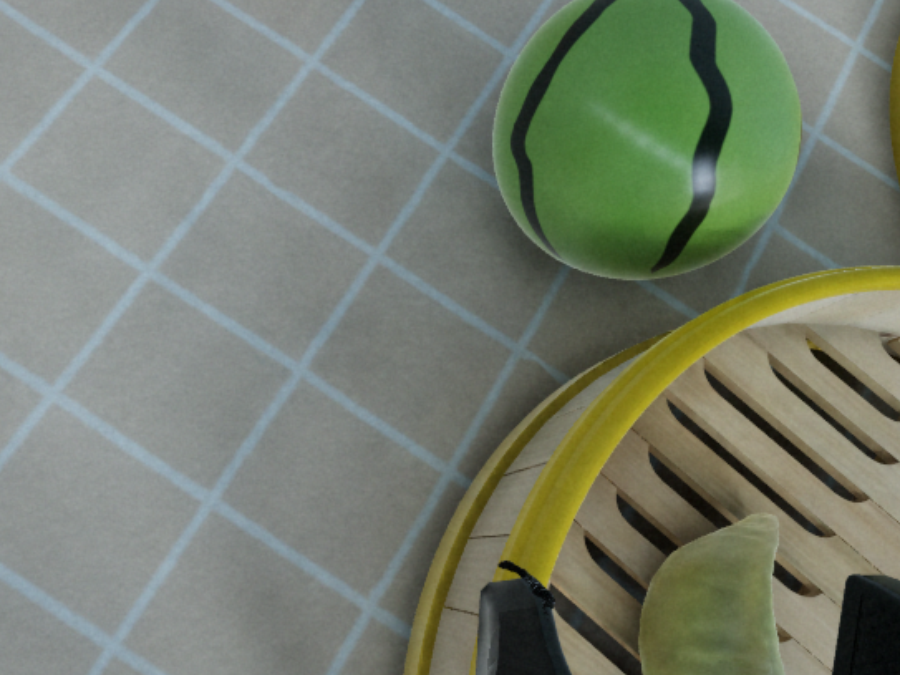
Looking at the wrist camera feed, what's the up/down separation between the green striped watermelon ball at [614, 151] and the gripper's pointing line? A rough figure will do. Answer in a sentence. -> It's 6 centimetres up.
Tell me whether the jaws would still fall short of the green striped watermelon ball at [614, 151] once pushed 5.9 centimetres along their axis. -> Yes
how much further does the gripper need to advance to be level with the green dumpling at [721, 582]
A rough figure will do. Tell me briefly. -> 7 centimetres ahead.
Give the lateral move that would center the gripper on point [761, 410]. A rough figure will do. Tell me briefly. -> Just about 6 centimetres to the right.
Camera frame question: should the TCP go up or down to point at point [866, 110]? Answer in a sentence. -> It's up.
